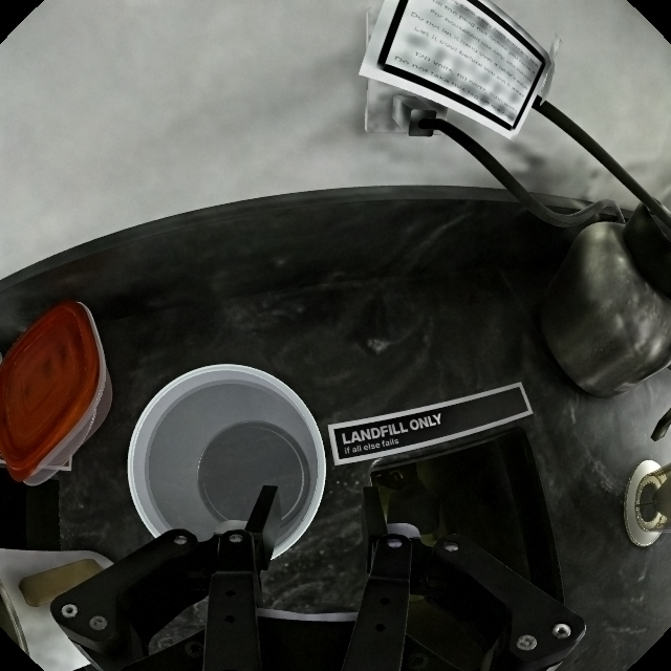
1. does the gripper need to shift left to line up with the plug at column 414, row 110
No
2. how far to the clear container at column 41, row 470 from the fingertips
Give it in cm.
Looks like 24.0 centimeters.
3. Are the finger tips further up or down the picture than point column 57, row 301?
In the picture, the finger tips appear further down.
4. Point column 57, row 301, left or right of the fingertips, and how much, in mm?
299 millimeters to the left to line up with point column 57, row 301.
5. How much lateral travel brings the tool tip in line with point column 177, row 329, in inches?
5.9 inches to the left.
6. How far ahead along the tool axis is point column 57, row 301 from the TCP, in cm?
Still 11.1 centimeters.
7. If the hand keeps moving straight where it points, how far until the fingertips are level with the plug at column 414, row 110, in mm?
Looks like 24 millimeters.
